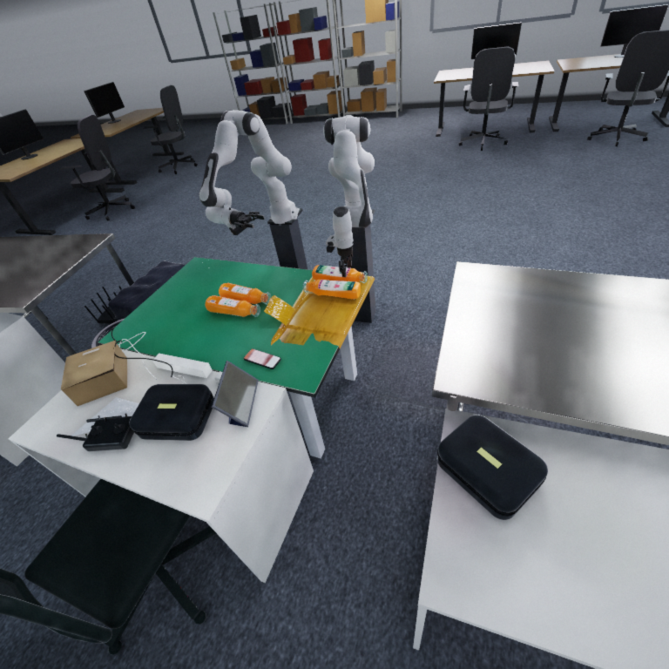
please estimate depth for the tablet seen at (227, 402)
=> About 1.36 m.
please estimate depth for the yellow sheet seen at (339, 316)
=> About 1.76 m.
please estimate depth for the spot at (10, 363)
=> About 2.10 m.
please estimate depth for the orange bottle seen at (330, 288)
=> About 1.83 m.
